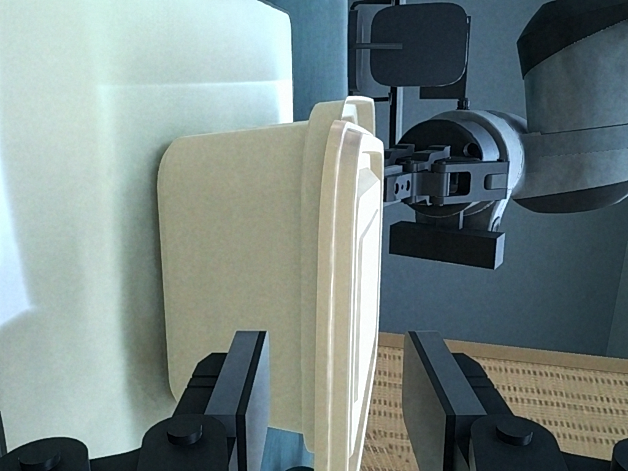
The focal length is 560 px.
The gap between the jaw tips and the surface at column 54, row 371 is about 0.066 m.
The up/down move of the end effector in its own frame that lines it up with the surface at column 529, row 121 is 0.042 m up.
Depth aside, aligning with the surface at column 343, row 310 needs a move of 0.002 m right and 0.008 m up.
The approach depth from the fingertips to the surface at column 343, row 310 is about 0.022 m.
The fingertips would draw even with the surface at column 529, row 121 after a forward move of 0.398 m.
